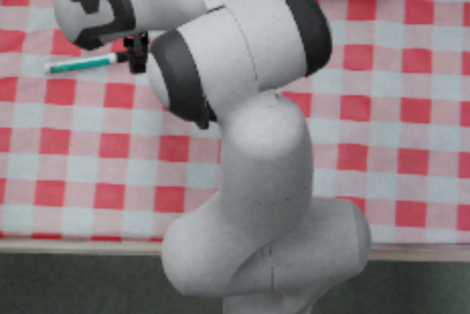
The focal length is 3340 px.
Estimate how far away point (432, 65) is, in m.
4.634
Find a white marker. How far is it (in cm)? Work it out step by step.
Location: (80, 63)
Opposite edges: (44, 69), (115, 58)
Apparent size = sqrt((115 - 44)^2 + (69 - 58)^2) = 72 px
Actual size ≈ 9.9 cm
Distance = focal length * actual size / apparent size = 3340 * 9.9 / 72 = 459.2 cm
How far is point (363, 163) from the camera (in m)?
4.551
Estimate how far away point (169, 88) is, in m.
3.808
